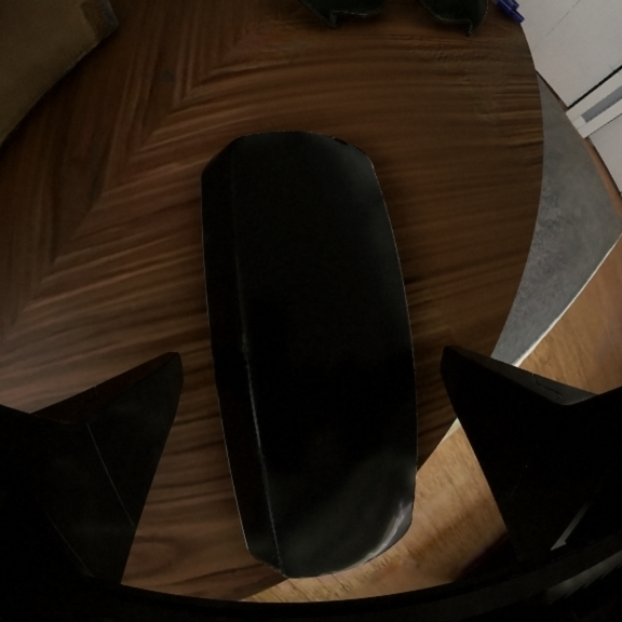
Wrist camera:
the black eyeglass case measured width = 6.4 centimeters
